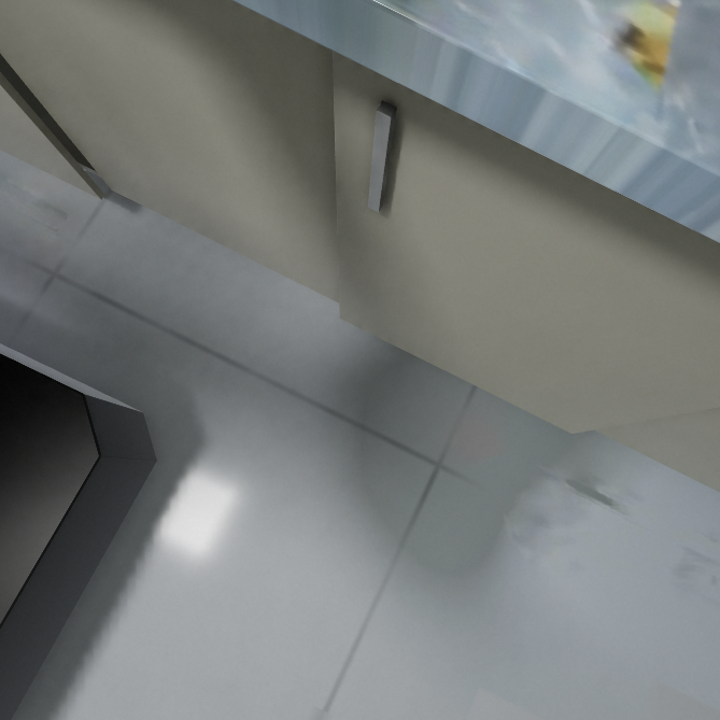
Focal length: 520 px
Which one is deeper in the image, the surface at (206,139) or the surface at (692,260)?
The surface at (206,139).
What depth would a depth sensor at the camera report for the surface at (584,211) (centimetres)?
About 36.0 cm.
How far back from the lens is the surface at (259,259) (centimetres)?
About 90.6 cm.
I want the one farther from the camera, the surface at (537,365) or the surface at (256,36).
The surface at (537,365).
camera to the surface at (632,411) distance pls
I need it in centimetres.
About 65.1 cm.
